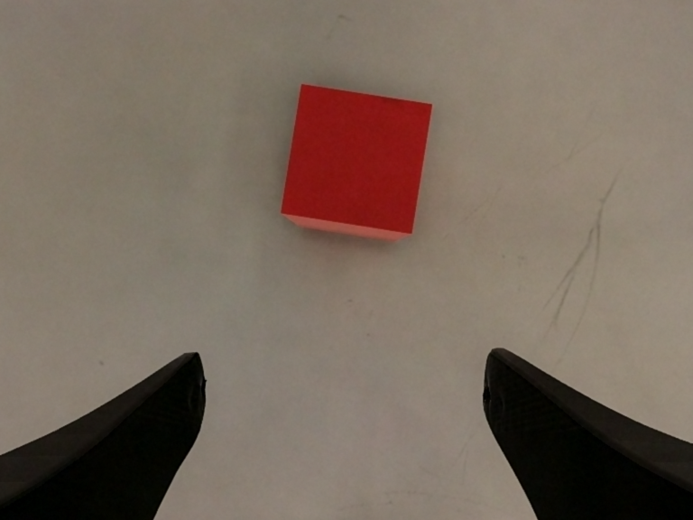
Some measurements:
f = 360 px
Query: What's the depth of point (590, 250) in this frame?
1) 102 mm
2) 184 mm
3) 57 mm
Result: 2
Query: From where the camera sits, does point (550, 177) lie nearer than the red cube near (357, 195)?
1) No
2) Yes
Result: 1
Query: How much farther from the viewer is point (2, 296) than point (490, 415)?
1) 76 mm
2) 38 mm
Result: 1
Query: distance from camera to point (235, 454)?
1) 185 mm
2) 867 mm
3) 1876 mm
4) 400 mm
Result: 1
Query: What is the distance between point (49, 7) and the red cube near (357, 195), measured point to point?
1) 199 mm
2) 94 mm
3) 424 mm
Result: 1
